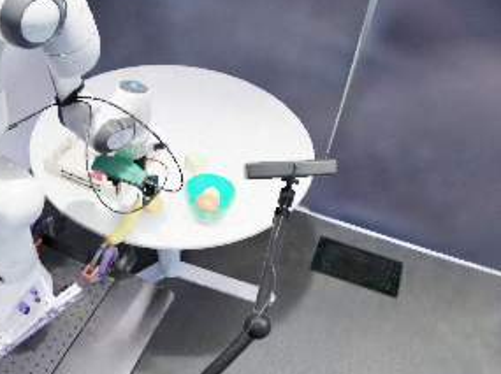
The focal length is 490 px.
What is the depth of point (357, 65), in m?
2.022
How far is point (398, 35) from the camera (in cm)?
189.6
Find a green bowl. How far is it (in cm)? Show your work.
Location: (224, 187)
Edge pixels: (184, 197), (235, 197)
Span in pixels = 235 - 184 = 51 px
Actual span ≈ 14.9 cm
Depth = focal length · actual span / span in pixels = 490 · 14.9 / 51 = 143.2 cm
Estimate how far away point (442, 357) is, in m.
1.957
